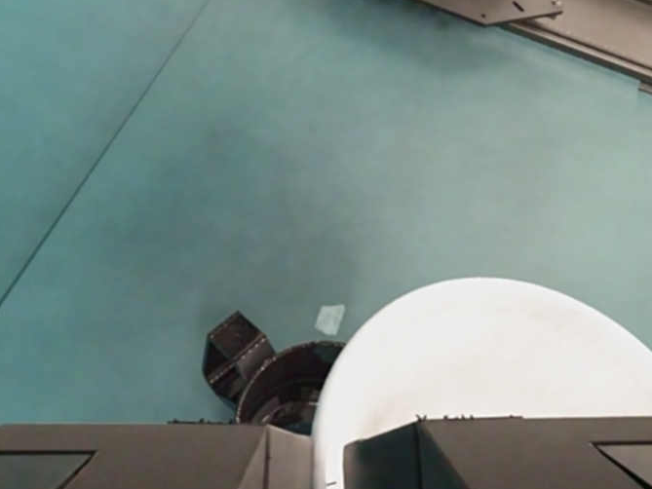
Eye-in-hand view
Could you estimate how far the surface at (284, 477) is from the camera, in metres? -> Its depth is about 0.066 metres.
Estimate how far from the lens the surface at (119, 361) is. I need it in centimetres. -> 29.0 centimetres or so.
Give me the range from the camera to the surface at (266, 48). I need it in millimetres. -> 449 millimetres, roughly.
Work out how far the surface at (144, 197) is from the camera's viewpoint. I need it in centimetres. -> Looks like 34.8 centimetres.
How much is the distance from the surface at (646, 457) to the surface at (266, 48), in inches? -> It comes to 17.2 inches.
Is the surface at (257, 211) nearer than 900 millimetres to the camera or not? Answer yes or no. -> Yes.
